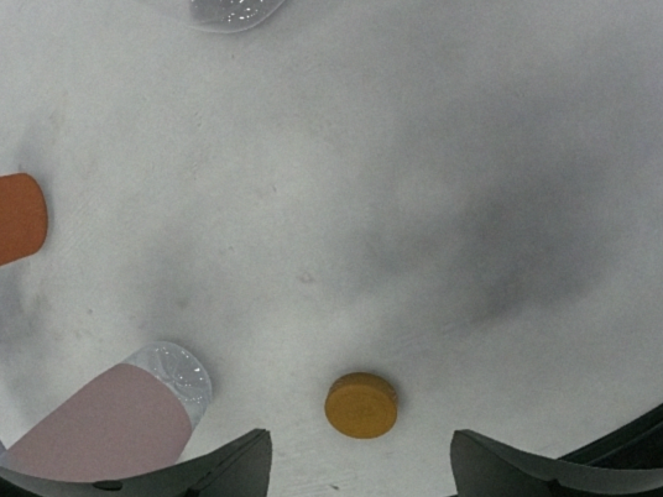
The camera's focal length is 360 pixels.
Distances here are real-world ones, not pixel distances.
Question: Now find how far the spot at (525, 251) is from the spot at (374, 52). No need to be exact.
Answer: 0.11 m.

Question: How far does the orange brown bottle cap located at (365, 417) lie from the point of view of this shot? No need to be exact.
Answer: 0.18 m.

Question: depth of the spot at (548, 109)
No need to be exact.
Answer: 0.13 m.

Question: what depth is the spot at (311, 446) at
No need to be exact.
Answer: 0.20 m.

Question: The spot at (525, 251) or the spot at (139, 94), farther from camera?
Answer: The spot at (139, 94).

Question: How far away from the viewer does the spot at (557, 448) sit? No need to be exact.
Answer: 0.17 m.

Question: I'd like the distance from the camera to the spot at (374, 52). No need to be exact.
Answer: 0.14 m.

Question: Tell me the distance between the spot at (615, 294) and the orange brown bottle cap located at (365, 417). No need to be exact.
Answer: 0.15 m.

